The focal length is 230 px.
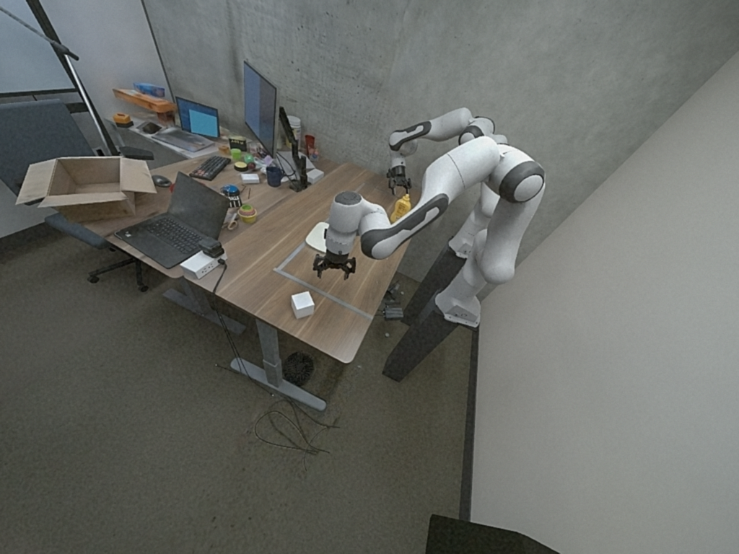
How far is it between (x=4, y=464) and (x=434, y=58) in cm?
290.1

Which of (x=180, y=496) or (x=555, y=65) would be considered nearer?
(x=180, y=496)

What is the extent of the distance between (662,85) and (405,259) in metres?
1.744

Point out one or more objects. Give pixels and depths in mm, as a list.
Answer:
- white power strip (205, 266): 893 mm
- keyboard (211, 172): 1408 mm
- white cube (298, 304): 854 mm
- monitor (255, 112): 1565 mm
- laptop (195, 211): 1096 mm
- open carton (72, 192): 1066 mm

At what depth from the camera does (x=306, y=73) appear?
1619 mm

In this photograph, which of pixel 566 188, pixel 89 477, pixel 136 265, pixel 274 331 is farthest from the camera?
pixel 136 265

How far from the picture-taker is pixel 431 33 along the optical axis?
4.176ft

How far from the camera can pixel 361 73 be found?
1.501 m

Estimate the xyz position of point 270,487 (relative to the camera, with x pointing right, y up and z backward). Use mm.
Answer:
(-503, -1079, -1194)

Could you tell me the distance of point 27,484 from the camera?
1.023 m

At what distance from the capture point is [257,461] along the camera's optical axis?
124.7 cm

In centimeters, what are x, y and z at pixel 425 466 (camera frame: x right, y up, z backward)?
(33.7, -114.3, -141.0)

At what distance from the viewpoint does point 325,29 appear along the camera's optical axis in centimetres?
143.3

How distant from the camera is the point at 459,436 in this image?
1.562 meters

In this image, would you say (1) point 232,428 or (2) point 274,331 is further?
(1) point 232,428

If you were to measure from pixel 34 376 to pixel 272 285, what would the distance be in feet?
4.985

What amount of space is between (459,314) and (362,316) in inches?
17.43

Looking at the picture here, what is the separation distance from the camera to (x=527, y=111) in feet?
4.349
